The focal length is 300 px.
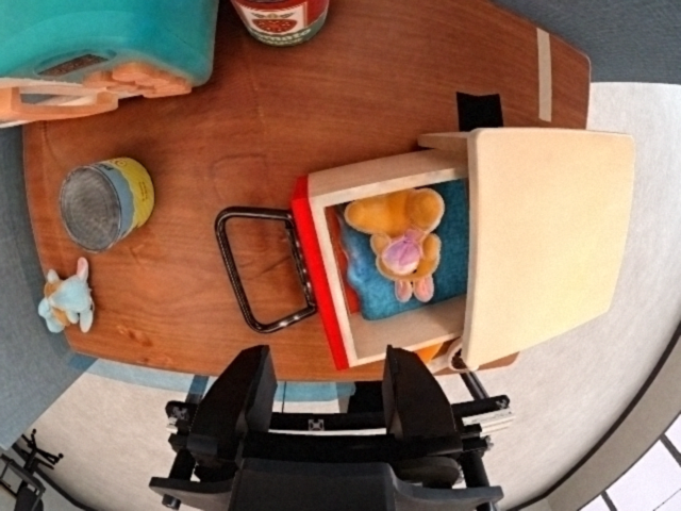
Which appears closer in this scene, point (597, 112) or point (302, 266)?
point (302, 266)

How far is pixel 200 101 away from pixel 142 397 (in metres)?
1.568

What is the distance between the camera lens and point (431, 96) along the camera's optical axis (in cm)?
20.1

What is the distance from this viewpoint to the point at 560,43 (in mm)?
182

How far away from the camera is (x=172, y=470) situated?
0.206ft

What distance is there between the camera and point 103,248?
0.166 m

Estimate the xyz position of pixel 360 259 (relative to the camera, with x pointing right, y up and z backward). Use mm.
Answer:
(13, -2, -196)

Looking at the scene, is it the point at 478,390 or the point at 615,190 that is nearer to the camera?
the point at 615,190

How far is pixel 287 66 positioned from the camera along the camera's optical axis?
0.183 m

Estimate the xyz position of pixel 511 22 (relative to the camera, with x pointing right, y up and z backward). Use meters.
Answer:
(0.152, 0.207, -0.175)

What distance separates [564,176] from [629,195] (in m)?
0.085

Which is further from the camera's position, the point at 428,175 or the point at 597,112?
the point at 597,112

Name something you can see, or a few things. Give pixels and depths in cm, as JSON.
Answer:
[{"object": "tin can", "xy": [125, 204], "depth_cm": 16.3}, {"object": "wooden drawer box", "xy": [544, 273], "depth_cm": 15.3}, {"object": "brown rabbit", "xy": [403, 257], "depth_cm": 15.2}]

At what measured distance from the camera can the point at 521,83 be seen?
7.84 inches

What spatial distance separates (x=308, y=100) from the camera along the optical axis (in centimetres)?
19.5

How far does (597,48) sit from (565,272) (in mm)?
250

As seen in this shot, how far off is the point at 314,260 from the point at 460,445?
110mm

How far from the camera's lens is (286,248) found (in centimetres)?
23.9
